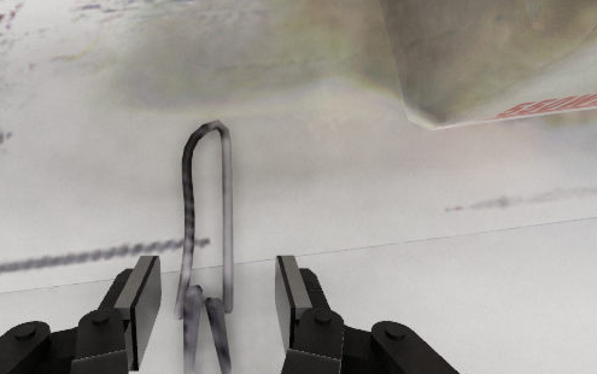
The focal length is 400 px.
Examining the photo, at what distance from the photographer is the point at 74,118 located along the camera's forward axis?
19.2 cm

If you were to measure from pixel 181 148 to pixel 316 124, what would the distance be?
7.2cm

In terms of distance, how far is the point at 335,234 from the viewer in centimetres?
20.6

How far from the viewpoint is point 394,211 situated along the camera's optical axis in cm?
21.3

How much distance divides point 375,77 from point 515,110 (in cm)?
6.6

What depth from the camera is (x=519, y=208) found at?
8.81 inches

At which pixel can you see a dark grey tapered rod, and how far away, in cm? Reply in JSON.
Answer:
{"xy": [214, 310], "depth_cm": 18.6}

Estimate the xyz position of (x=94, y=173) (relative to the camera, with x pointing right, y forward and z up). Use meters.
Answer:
(-0.105, 0.190, 0.007)

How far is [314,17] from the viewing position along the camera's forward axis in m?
0.22

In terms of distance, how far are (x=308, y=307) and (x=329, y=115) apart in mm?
117

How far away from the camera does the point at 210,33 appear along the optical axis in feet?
0.69

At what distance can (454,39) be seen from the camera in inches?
6.51

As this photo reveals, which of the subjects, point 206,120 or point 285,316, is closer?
point 285,316

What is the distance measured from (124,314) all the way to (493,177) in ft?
0.62

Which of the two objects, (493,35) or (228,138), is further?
(228,138)

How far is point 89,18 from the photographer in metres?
0.20

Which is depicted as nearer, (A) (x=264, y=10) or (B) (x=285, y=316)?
(B) (x=285, y=316)

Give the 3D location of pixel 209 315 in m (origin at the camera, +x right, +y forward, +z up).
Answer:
(-0.042, 0.187, -0.059)
